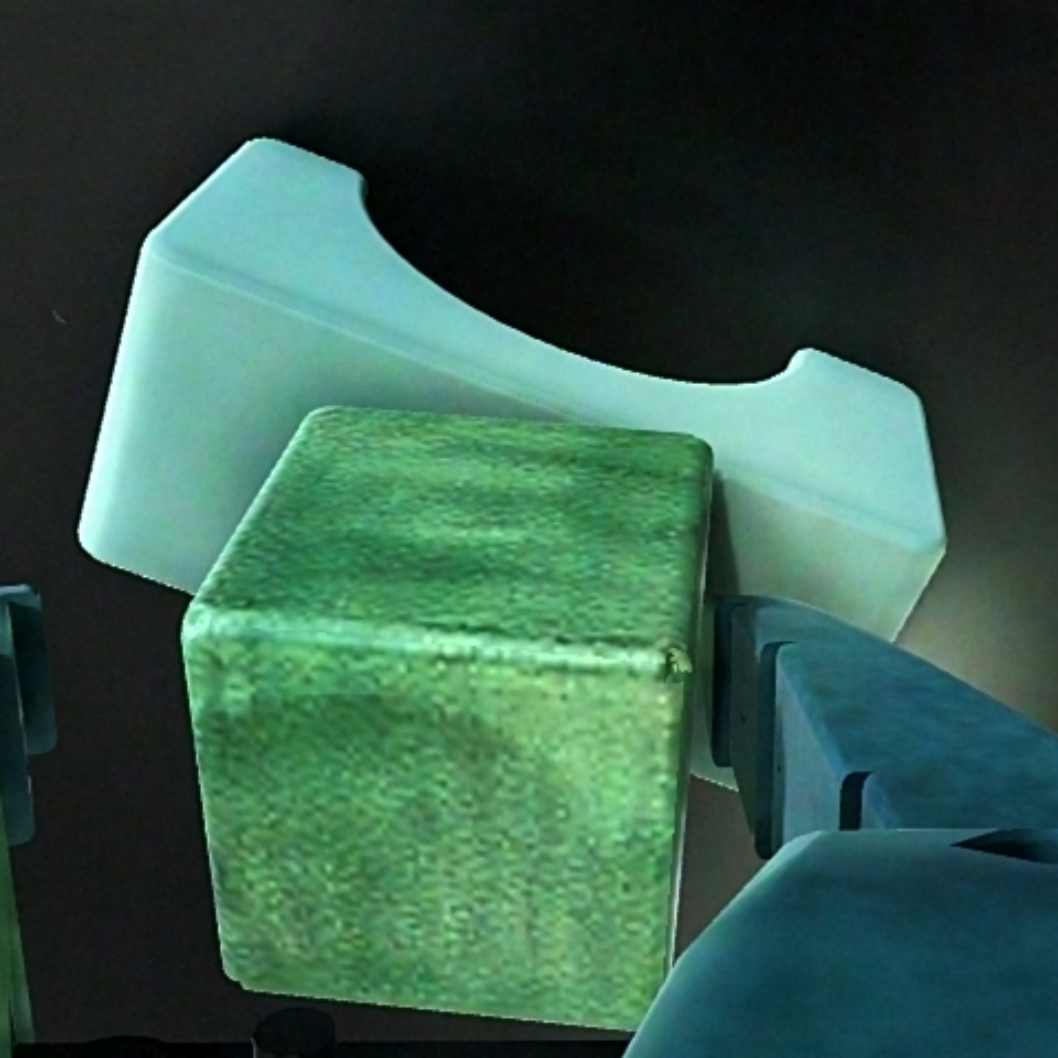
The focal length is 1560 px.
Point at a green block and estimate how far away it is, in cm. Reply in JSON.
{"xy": [525, 600], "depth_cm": 8.9}
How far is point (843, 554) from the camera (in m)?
0.11
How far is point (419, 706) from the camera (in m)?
0.09
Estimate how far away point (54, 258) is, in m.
0.14
